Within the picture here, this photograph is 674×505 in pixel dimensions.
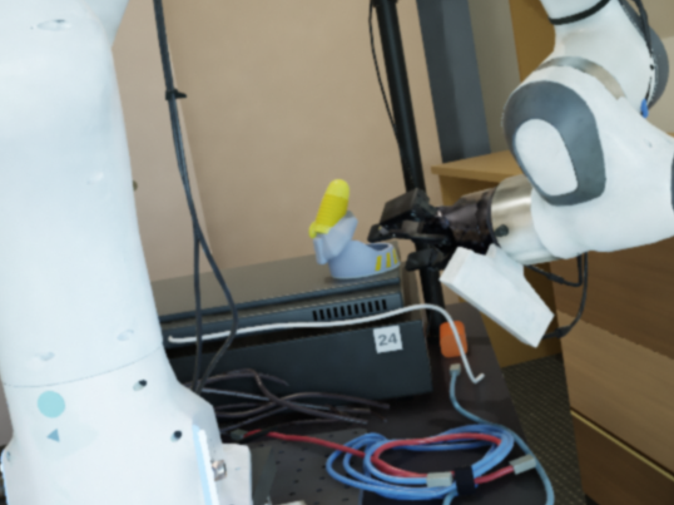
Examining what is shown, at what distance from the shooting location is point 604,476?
1868mm

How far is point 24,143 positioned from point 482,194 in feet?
1.627

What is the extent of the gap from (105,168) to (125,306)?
9.2cm

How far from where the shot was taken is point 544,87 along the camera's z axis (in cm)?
70.7

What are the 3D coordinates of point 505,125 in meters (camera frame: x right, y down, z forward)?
(0.143, -0.108, 0.740)

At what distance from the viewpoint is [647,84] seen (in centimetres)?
75.6

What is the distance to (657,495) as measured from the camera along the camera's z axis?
1657mm

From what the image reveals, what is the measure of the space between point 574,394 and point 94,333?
1.569m

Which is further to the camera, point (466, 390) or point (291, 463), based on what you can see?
point (466, 390)

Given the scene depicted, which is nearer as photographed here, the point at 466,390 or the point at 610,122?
the point at 610,122

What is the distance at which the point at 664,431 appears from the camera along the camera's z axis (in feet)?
5.178

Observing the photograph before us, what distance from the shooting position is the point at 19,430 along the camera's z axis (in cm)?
56.1

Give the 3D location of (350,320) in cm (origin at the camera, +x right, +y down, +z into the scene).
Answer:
(1.5, 7.6, 97.1)

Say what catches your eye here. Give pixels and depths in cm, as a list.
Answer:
- black computer (326, 297): 101.2 cm
- yellow handled ring (332, 239): 102.9 cm

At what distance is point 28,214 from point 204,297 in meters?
0.587

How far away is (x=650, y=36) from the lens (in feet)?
2.523

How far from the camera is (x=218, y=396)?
1.005 m

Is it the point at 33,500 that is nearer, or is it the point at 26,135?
the point at 26,135
